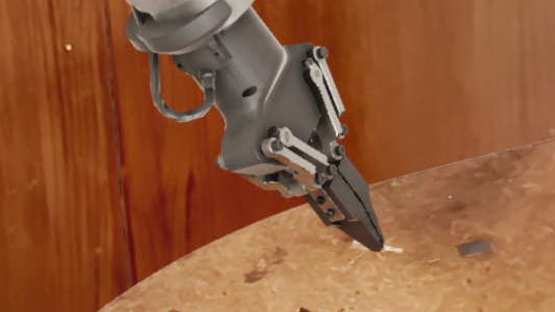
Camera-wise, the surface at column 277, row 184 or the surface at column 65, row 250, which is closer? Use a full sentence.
Looking at the surface at column 277, row 184 and the surface at column 65, row 250, what sits nearer the lens is the surface at column 277, row 184.
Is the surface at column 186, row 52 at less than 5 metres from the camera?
Yes.
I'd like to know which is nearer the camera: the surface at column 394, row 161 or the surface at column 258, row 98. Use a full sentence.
Comparing how far the surface at column 394, row 161 and the surface at column 258, row 98 are from the camera, the nearer is the surface at column 258, row 98.
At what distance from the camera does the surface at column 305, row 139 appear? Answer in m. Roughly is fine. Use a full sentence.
The photo places the surface at column 305, row 139 at a depth of 2.1 metres.
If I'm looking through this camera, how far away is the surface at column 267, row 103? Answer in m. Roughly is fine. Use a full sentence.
The surface at column 267, row 103 appears at a camera distance of 2.1 metres.
